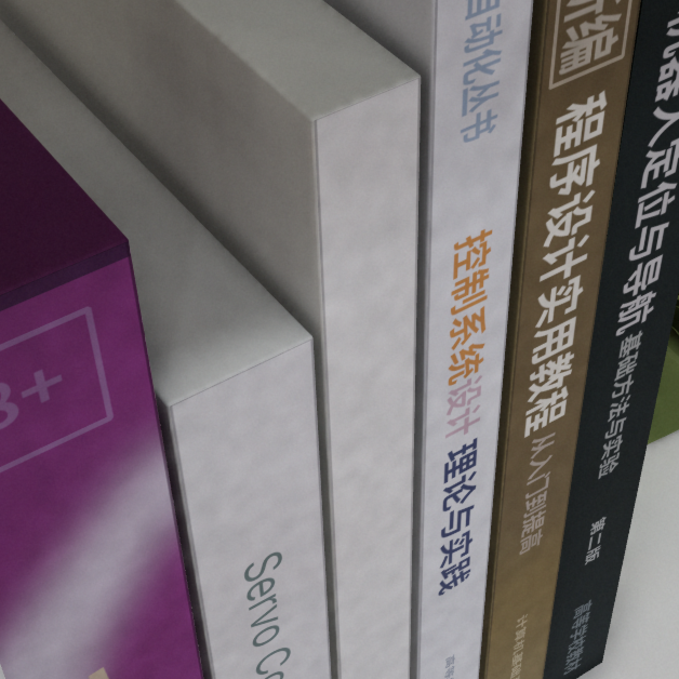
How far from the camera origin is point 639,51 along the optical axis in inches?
9.12

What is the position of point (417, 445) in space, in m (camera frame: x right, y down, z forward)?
(0.015, 0.020, 0.263)

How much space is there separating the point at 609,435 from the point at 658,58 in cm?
9.5

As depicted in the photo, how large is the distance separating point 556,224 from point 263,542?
0.077m

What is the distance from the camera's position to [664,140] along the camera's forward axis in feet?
0.821

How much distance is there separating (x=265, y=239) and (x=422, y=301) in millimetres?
29

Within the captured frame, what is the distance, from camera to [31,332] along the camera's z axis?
18.9 cm

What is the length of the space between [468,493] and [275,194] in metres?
0.090

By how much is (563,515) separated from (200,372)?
120 millimetres

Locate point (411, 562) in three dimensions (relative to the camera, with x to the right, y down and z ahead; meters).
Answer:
(0.015, 0.046, 0.283)

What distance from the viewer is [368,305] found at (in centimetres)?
22.8

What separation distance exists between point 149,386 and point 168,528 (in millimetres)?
33

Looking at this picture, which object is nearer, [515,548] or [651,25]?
[651,25]

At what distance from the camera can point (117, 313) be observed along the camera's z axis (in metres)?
0.196

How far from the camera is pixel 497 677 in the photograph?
1.112 ft

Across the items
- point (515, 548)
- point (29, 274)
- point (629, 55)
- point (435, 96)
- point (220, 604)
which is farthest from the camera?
point (515, 548)

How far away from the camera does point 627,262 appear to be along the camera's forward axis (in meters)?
0.267

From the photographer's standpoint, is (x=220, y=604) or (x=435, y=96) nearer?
(x=435, y=96)

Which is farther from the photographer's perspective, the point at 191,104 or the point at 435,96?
the point at 191,104

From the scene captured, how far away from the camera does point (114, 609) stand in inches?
9.26

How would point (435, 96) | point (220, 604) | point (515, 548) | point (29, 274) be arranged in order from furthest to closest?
point (515, 548) > point (220, 604) > point (435, 96) > point (29, 274)

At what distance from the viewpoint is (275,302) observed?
0.231m

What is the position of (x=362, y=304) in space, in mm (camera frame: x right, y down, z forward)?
(4, -6, 227)
